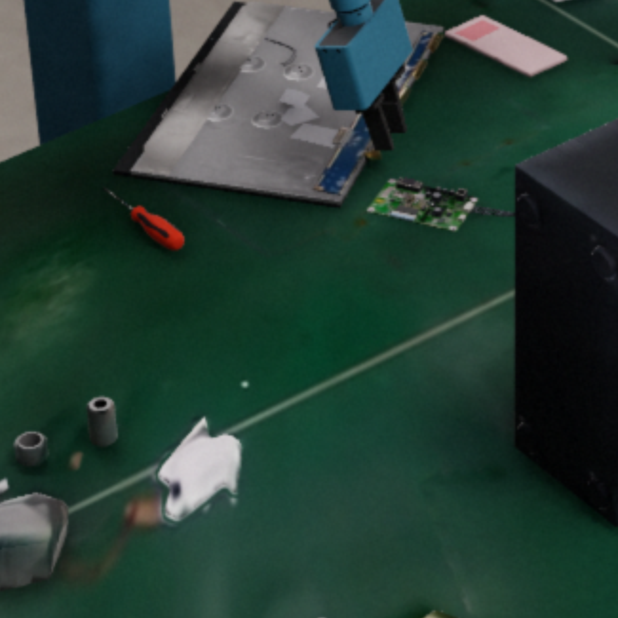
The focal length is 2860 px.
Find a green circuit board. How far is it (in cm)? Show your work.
Location: (394, 198)
Endpoints: (378, 192), (469, 212)
Size in the image = √((469 - 378)² + (212 - 192)²) = 93 px
Physical size ≈ 11.6 cm
Distance = focal length × physical size / size in the image = 2860 × 11.6 / 93 = 356.7 cm
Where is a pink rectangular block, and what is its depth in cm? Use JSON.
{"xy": [487, 29], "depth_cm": 370.1}
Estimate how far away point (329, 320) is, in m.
3.199
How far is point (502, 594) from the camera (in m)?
2.835
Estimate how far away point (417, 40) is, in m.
3.666
